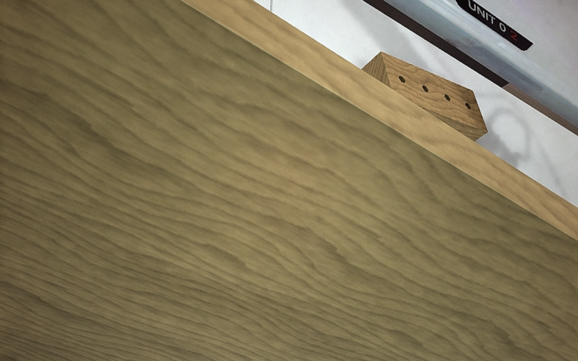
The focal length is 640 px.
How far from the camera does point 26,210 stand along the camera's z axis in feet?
0.500

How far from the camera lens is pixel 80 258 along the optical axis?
168 mm

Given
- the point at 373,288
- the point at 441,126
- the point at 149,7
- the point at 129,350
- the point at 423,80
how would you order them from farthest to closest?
the point at 423,80, the point at 129,350, the point at 373,288, the point at 441,126, the point at 149,7

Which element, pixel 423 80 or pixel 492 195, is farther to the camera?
pixel 423 80

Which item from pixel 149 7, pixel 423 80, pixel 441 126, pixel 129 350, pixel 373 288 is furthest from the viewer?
pixel 423 80

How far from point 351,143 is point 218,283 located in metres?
0.066

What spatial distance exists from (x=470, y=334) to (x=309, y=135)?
0.092 meters

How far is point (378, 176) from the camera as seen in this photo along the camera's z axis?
13.2cm

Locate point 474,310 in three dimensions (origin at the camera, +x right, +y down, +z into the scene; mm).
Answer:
(50, 35, 172)

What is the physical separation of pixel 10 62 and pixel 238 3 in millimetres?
43

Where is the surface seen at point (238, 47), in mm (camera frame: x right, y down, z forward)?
(-9, -23, 109)

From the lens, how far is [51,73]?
11.7 centimetres

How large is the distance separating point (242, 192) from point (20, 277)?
0.079 m

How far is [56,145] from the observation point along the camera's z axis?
13.3 centimetres

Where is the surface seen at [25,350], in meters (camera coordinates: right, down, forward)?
(-0.090, 0.058, 0.218)

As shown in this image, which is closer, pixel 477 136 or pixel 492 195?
pixel 492 195

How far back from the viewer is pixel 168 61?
11.3 cm

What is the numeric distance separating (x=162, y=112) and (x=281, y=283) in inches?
2.58

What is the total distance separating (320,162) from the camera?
0.429ft

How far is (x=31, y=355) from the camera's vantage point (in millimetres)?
221

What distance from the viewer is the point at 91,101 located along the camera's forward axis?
122 mm

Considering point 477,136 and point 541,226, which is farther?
point 477,136

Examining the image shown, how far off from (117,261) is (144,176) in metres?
0.039
